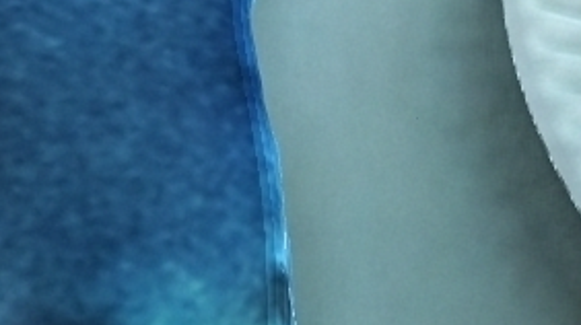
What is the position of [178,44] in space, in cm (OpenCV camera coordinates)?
(-2.0, -2.2, 24.0)

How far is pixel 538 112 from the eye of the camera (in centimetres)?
25.7

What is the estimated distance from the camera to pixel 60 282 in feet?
0.697

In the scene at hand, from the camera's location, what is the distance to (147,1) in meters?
0.245

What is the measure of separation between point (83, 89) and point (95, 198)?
2.3 centimetres

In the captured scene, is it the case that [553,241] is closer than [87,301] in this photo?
No

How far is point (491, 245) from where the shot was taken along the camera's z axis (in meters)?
0.252

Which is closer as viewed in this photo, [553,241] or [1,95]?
[1,95]

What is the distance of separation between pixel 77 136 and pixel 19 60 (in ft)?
0.068

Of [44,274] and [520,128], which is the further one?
[520,128]

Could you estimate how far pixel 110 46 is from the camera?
0.785ft

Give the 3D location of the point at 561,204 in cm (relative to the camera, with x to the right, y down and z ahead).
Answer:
(5.1, 0.8, 25.8)

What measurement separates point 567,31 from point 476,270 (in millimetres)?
54

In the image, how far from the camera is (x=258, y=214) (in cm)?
22.0

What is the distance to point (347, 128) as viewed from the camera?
0.859 ft

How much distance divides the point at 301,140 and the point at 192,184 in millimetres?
41

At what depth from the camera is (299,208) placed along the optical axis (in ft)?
0.824
